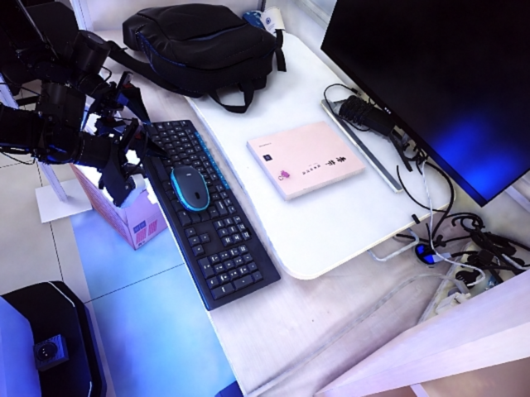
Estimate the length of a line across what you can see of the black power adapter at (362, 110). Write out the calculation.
Real size: about 13.7 cm
Edge pixels: (344, 101), (394, 127)
Apparent size = sqrt((394 - 344)^2 + (127 - 101)^2) = 56 px
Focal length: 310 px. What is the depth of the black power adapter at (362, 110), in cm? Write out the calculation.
Depth = focal length * real size / apparent size = 310 * 13.7 / 56 = 75.8 cm
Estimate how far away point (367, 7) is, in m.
0.670
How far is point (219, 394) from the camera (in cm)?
78.7
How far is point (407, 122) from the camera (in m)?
0.660
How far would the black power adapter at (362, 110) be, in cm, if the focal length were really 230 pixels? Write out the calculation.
Depth = focal length * real size / apparent size = 230 * 13.7 / 56 = 56.3 cm
